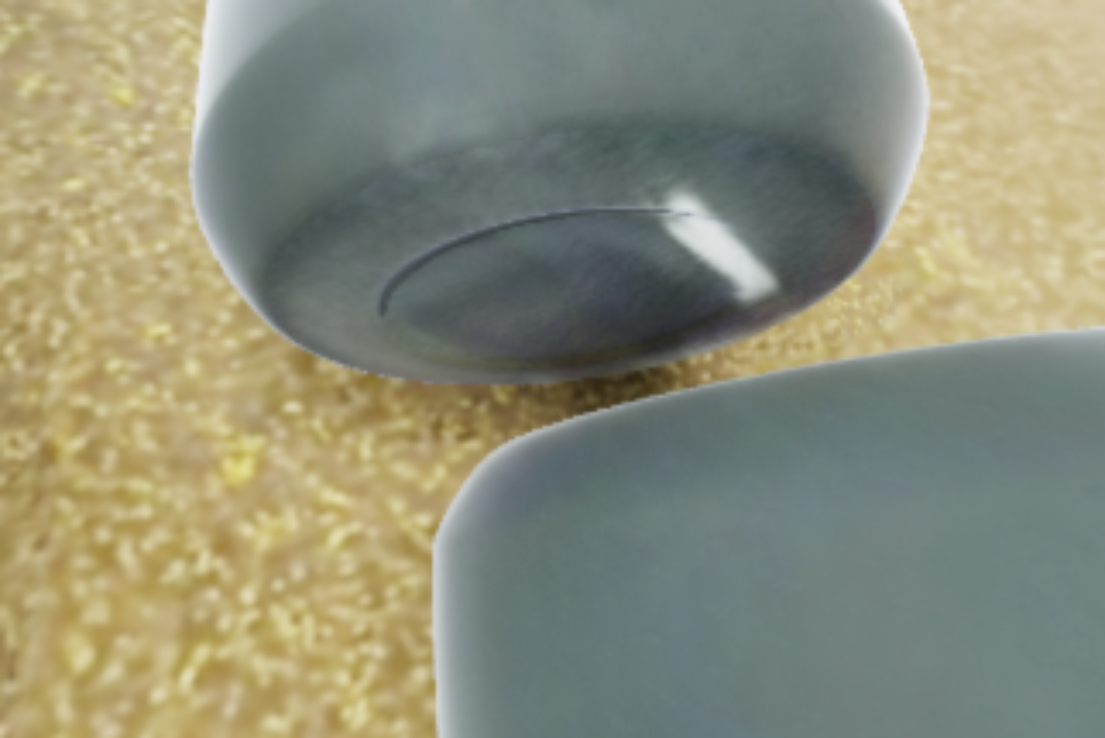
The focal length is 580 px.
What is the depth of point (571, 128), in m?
0.073
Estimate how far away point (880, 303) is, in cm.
26.5
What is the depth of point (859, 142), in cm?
8.6
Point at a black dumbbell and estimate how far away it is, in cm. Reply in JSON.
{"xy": [705, 132], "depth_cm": 7.6}
